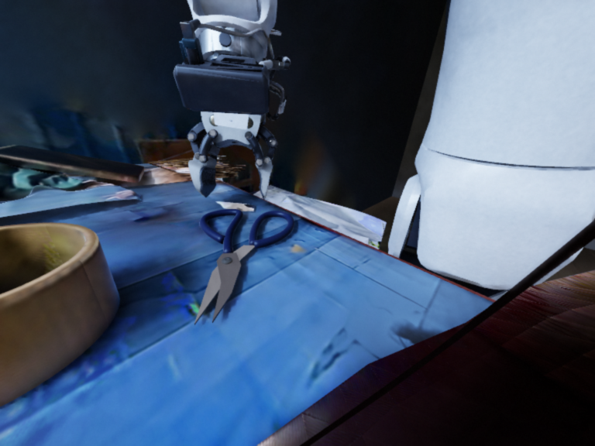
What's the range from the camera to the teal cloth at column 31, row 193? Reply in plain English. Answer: From where the picture was taken, the teal cloth at column 31, row 193 is about 242 mm away.
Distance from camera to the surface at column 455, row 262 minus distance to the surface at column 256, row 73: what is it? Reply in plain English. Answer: The extra depth of the surface at column 455, row 262 over the surface at column 256, row 73 is 175 mm.
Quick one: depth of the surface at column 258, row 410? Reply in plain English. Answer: The range from the camera to the surface at column 258, row 410 is 89 mm.
